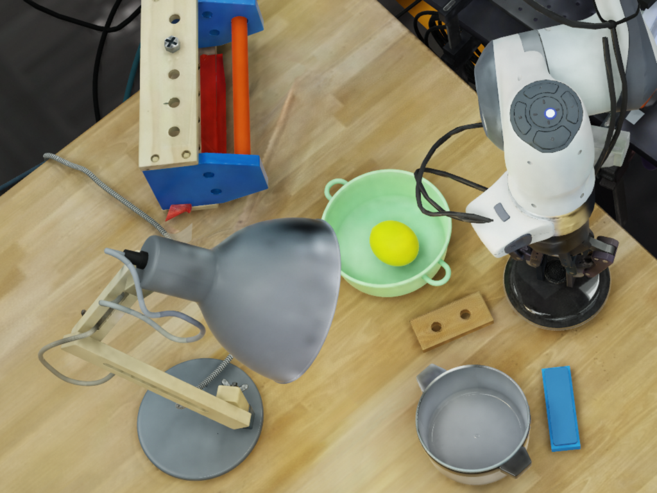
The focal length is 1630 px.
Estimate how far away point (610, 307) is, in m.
1.87
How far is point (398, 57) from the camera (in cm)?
206.9
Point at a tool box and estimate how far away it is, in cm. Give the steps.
Position in the image: (167, 142)
Endpoints: (139, 110), (249, 110)
Apparent size = 249 - 139 = 110 px
Physical size ≈ 13.6 cm
Depth = focal length * physical size / apparent size = 1630 * 13.6 / 110 = 201.5 cm
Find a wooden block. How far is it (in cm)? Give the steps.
Position in the image: (450, 312)
Endpoints: (415, 336), (486, 306)
Apparent size = sqrt((486 - 415)^2 + (336 - 306)^2) = 77 px
Physical size ≈ 8.9 cm
Depth = focal length * physical size / apparent size = 1630 * 8.9 / 77 = 188.4 cm
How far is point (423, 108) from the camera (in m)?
2.03
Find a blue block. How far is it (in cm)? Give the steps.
Position in the image: (559, 398)
Endpoints: (555, 367), (566, 450)
Apparent size = sqrt((566 - 555)^2 + (450 - 367)^2) = 84 px
Physical size ≈ 9.7 cm
Depth = focal length * physical size / apparent size = 1630 * 9.7 / 84 = 188.2 cm
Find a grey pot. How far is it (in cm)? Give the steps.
Position in the image: (478, 399)
Endpoints: (473, 364), (473, 485)
Apparent size = 485 - 364 = 121 px
Physical size ≈ 13.2 cm
Depth = focal length * physical size / apparent size = 1630 * 13.2 / 121 = 177.8 cm
